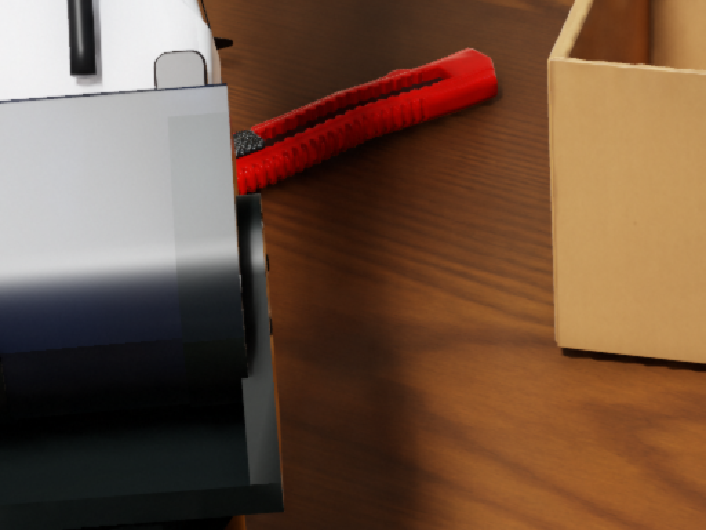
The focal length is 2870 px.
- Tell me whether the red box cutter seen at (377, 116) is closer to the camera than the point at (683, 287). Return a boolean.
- False
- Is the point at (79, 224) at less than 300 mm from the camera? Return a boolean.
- False
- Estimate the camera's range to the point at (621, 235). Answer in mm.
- 845 mm.
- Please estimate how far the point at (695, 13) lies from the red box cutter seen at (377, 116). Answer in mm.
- 115 mm.
